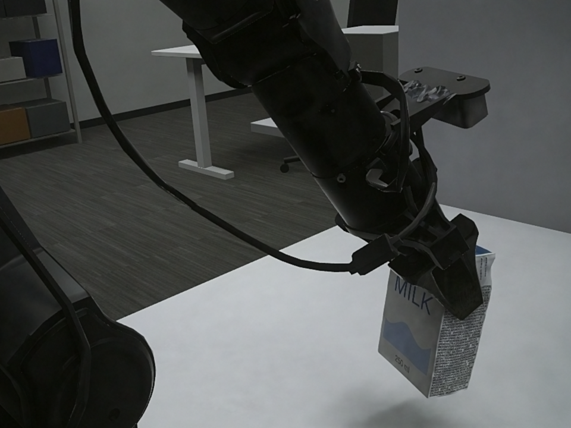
Relative to the camera, pixel (479, 253) sits at a depth of 43 centimetres.
Relative to the camera, pixel (458, 163) sits at a depth of 92 centimetres.
Relative to the camera, pixel (336, 309) sits at a depth of 67 centimetres.
Relative to the camera, pixel (328, 396) sits at a depth of 54 centimetres.
Relative to the camera, pixel (507, 302) sits at a depth of 67 centimetres.
